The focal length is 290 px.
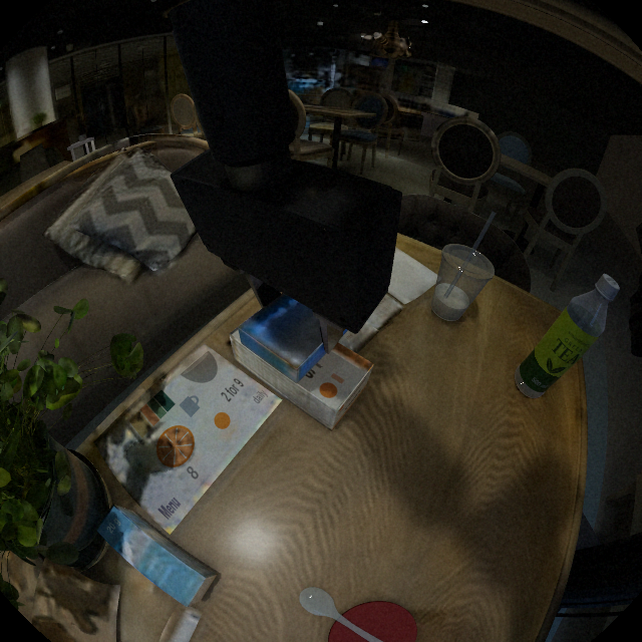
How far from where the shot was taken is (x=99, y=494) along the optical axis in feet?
0.697

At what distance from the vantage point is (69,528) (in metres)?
0.144

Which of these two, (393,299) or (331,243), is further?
(393,299)

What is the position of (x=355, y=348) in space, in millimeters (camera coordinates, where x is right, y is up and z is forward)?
(48, -38, 395)

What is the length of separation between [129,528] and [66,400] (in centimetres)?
14.7

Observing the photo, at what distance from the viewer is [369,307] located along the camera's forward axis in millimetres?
178

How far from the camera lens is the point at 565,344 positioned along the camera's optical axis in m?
0.276

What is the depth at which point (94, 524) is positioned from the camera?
0.182 m

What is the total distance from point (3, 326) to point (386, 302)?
1.577 feet

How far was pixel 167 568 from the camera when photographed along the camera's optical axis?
0.528ft

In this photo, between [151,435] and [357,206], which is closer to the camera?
[357,206]

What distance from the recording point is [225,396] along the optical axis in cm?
33.3

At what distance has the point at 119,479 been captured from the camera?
23.8 cm

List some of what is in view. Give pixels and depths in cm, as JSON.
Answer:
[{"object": "red round coaster", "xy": [365, 616], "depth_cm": 16.9}, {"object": "small light blue carton", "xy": [182, 582], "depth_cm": 15.5}, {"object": "green potted plant", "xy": [66, 521], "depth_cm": 14.2}, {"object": "plastic spoon", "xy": [316, 600], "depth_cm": 17.8}, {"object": "plastic bottle", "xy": [546, 362], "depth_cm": 30.9}]

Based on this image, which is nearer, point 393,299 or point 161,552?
point 161,552

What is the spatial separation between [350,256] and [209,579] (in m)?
0.289

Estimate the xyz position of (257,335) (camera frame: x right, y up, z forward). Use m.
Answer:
(-0.059, -0.013, 0.263)

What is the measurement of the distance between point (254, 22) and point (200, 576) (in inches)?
14.05
